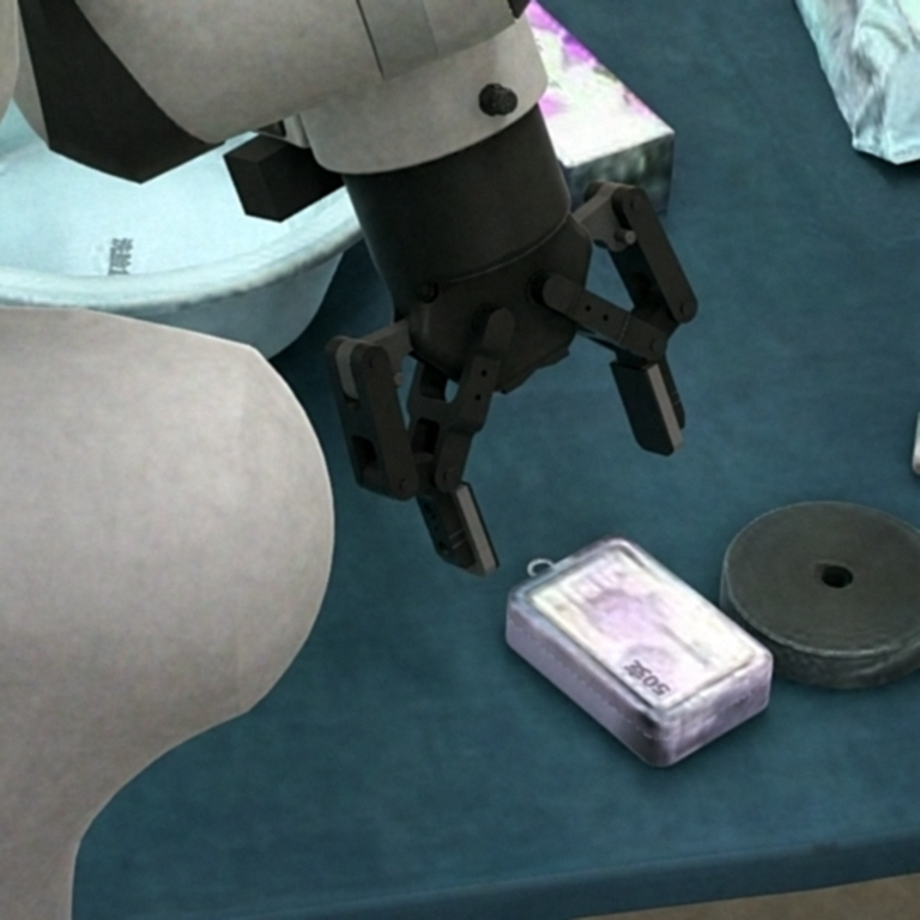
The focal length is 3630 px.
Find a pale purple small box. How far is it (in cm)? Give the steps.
Position in the image: (647, 627)
Opposite edges: (586, 711), (687, 585)
Size in pixels = sqrt((687 - 586)^2 + (711 - 585)^2) = 161 px
Actual size: about 6.5 cm
Depth = focal length * actual size / size in pixels = 3630 * 6.5 / 161 = 146.6 cm
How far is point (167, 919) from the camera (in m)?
1.281
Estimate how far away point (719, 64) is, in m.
1.685
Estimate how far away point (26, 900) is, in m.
0.952
